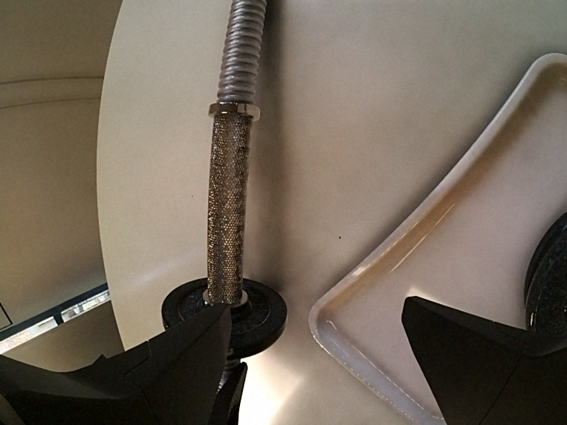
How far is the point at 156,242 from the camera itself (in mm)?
299

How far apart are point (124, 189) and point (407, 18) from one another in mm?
377

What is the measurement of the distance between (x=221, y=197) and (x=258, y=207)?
50 mm

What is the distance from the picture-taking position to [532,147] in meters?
0.087

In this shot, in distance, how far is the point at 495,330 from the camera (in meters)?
0.043

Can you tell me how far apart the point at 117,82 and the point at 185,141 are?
0.194m

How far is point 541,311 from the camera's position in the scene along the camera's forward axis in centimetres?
7.7

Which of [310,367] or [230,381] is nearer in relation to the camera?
[230,381]

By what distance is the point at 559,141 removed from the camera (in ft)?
0.248

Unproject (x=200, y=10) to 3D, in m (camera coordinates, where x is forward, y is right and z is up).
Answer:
(0.177, -0.077, 0.187)

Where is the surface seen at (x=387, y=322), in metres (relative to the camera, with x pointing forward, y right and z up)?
(0.159, 0.073, -0.077)

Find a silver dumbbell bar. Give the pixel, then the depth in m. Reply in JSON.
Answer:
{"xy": [222, 271], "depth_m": 0.159}

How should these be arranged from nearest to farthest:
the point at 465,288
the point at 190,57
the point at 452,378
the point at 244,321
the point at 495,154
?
the point at 452,378 < the point at 495,154 < the point at 465,288 < the point at 244,321 < the point at 190,57

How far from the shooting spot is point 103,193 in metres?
0.373

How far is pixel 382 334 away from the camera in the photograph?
0.534ft

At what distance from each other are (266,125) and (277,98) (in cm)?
2.2

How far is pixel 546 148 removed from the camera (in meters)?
0.082

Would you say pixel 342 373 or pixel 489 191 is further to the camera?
pixel 342 373
